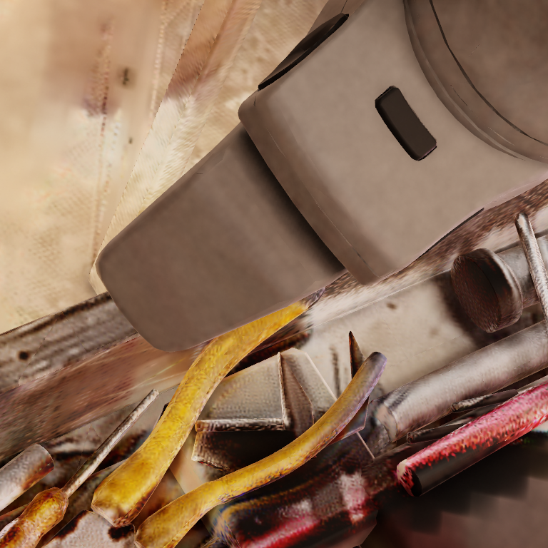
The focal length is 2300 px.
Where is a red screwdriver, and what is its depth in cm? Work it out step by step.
Location: (521, 421)
Edges: (475, 418), (495, 451)
Size in the image = √((495 - 475)² + (451 - 418)²) = 39 px
Physical size ≈ 1.3 cm
Distance from the camera = focal length · physical size / size in the image = 2300 · 1.3 / 39 = 76.7 cm
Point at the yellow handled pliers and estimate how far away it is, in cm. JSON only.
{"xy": [110, 529], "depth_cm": 75.4}
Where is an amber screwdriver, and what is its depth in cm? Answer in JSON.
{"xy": [37, 519], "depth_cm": 75.3}
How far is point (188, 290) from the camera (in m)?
0.667
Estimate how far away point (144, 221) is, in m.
0.664
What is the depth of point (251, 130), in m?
0.638
